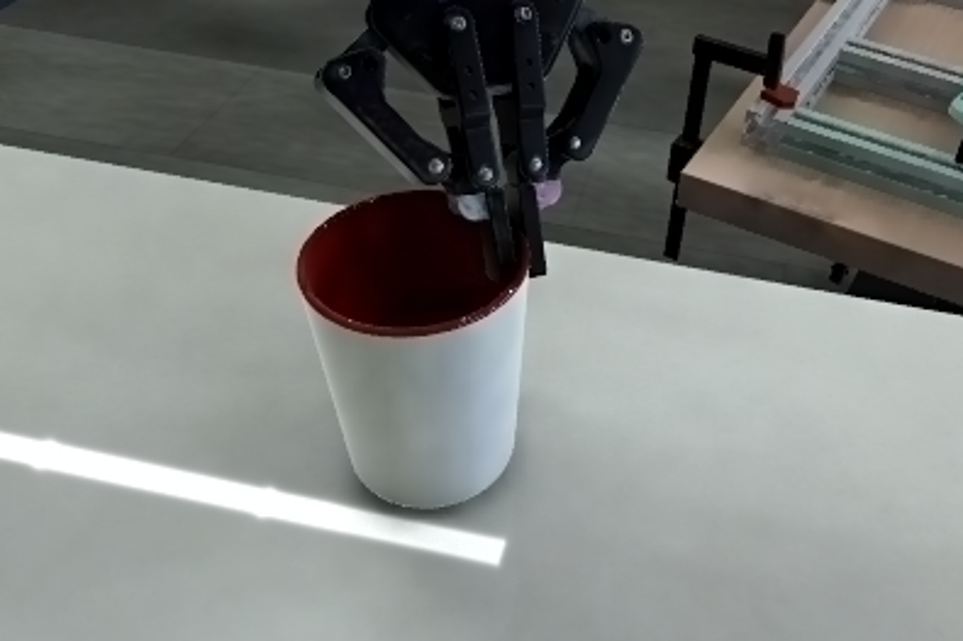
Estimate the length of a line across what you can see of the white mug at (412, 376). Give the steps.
True span ~ 13.3 cm
Endpoints: (412, 190), (412, 506)
Span in the image = 506 - 190 = 316 px
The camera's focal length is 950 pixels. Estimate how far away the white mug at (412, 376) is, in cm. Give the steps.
Distance = focal length * true span / span in the image = 950 * 13.3 / 316 = 40.0 cm
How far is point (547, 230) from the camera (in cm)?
200.0
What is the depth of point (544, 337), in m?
0.50
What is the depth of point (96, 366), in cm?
46.1
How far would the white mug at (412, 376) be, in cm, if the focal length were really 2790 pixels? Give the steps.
Distance = focal length * true span / span in the image = 2790 * 13.3 / 316 = 117.4 cm
